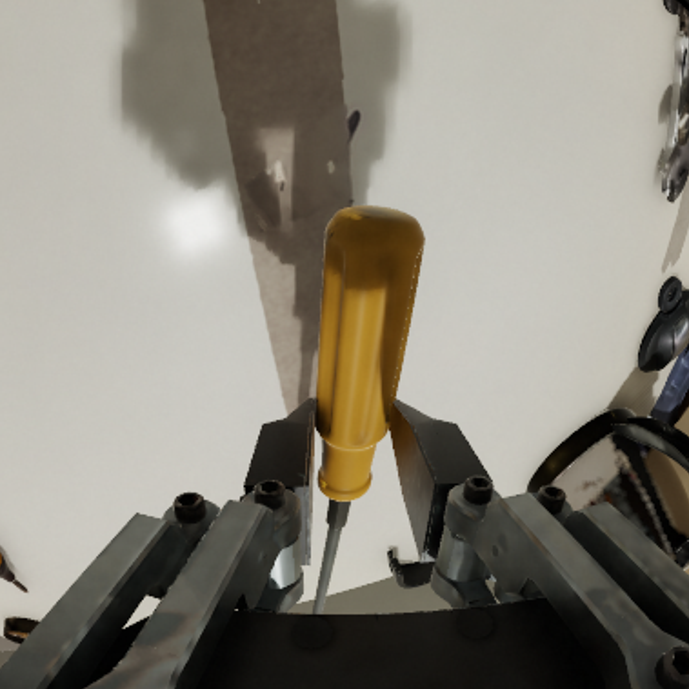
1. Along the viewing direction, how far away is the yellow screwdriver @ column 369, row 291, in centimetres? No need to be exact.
9
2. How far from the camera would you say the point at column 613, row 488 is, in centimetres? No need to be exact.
29
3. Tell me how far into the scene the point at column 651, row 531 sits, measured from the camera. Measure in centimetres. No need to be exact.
26
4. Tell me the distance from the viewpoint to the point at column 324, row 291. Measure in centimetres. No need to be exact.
10
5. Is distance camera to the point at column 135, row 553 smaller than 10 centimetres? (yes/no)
Yes
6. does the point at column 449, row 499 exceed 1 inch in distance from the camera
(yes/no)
Yes
